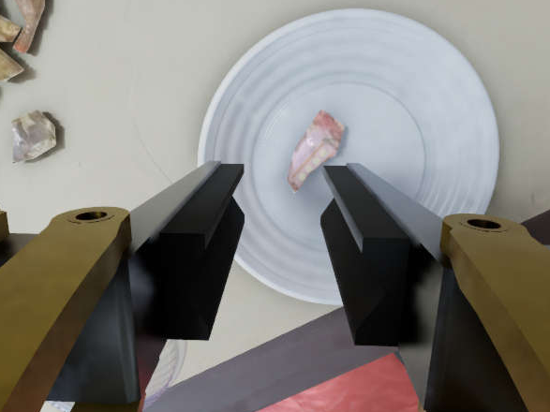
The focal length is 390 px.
* **distance camera to the silver wrapped candy @ [28, 146]:** 17.5 centimetres
* **the surface at [429, 204] distance to camera:** 18.4 centimetres
* **point-to-point distance the surface at [285, 47]–the surface at [490, 145]:** 9.5 centimetres
* **the surface at [268, 263] depth (from camera):** 18.6 centimetres
